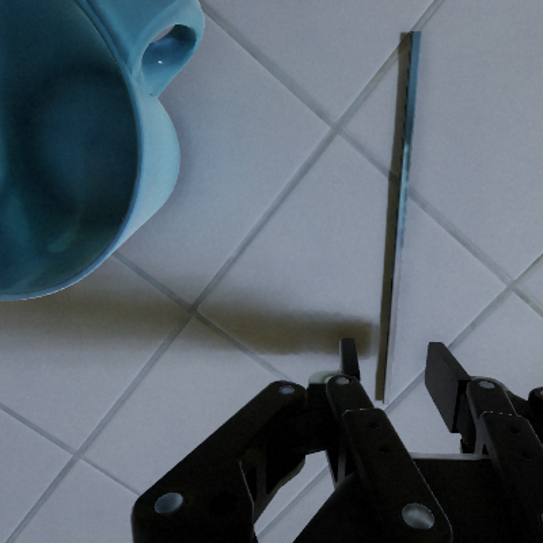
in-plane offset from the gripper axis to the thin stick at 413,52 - Right 0.6 centimeters / up 13.2 centimeters
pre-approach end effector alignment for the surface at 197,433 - Left 10.0 centimeters / down 5.4 centimeters
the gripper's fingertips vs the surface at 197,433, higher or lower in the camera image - Higher
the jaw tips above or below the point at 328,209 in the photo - Below
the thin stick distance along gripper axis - 0.9 centimeters
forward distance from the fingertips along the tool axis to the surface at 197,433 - 1.9 centimeters
